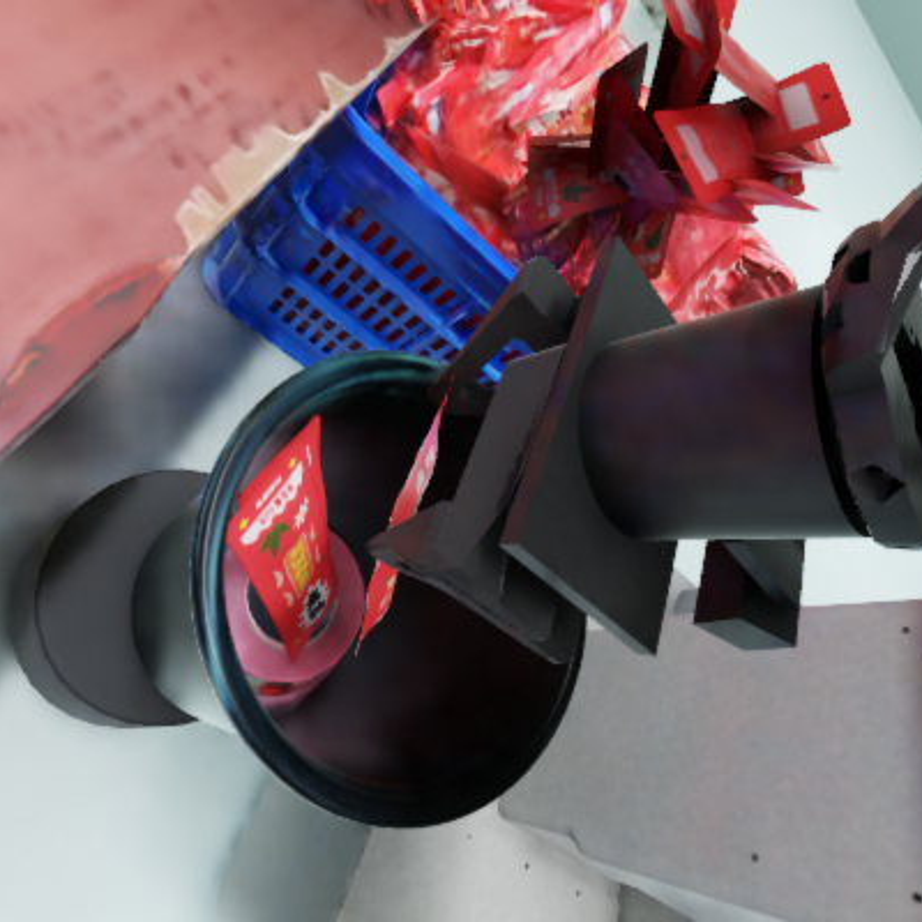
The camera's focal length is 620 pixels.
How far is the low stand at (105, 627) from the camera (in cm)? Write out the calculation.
Actual span ≈ 18.8 cm
Edge pixels: (102, 725), (111, 484)
Apparent span = √((111 - 102)² + (725 - 484)²) = 241 px
Distance = focal length × actual span / apparent span = 620 × 18.8 / 241 = 48.4 cm
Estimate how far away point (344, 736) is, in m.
0.44
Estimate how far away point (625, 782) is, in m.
0.43
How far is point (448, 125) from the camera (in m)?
0.60
